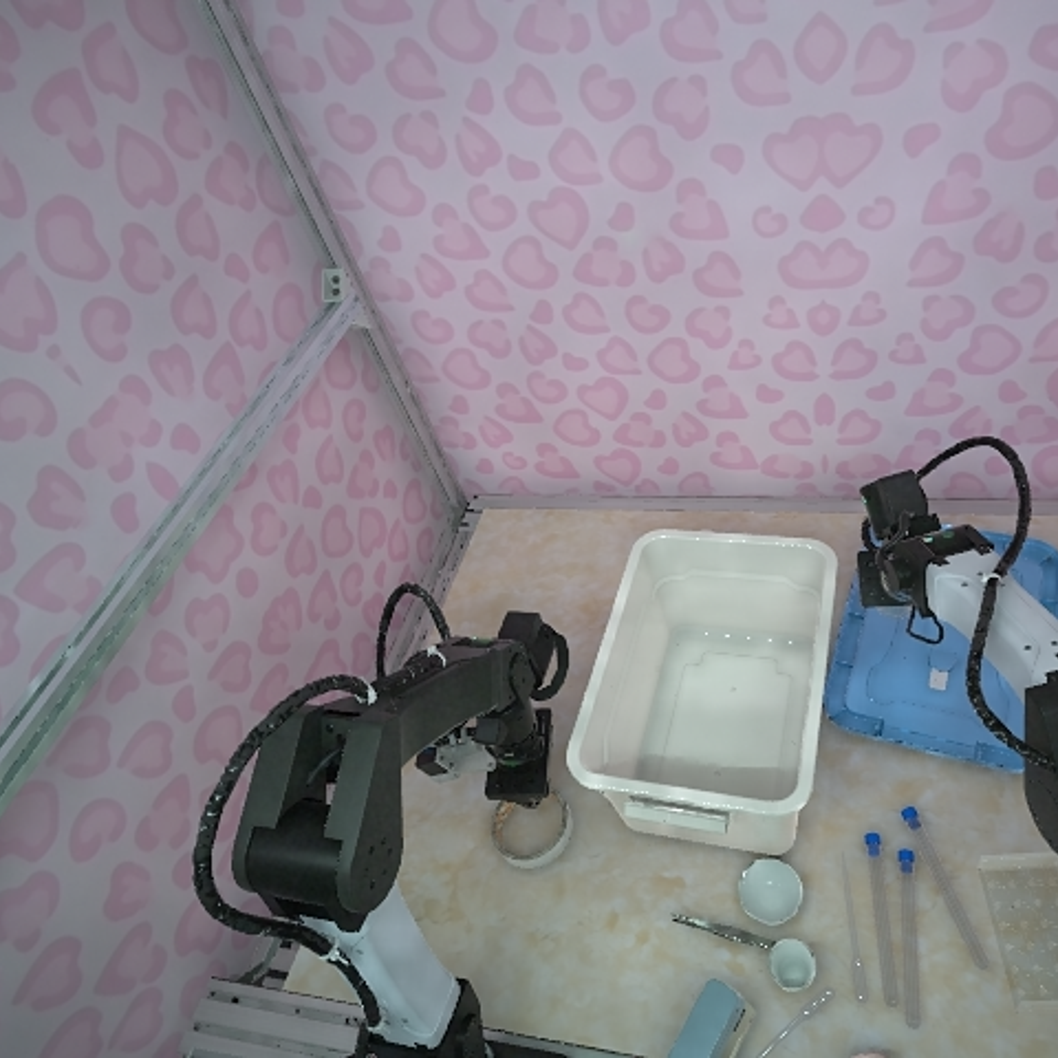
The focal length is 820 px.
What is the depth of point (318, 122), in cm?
93.9
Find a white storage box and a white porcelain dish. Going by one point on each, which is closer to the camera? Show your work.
White storage box: pixel (697, 719), depth ≈ 99.7 cm
White porcelain dish: pixel (763, 898), depth ≈ 84.7 cm
Depths: 84.7 < 99.7
Answer: white porcelain dish
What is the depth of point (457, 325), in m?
1.12
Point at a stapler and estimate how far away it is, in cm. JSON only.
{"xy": [708, 1017], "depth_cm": 72.6}
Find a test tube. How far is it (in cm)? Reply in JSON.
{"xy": [889, 999], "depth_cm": 75.8}
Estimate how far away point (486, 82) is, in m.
0.88
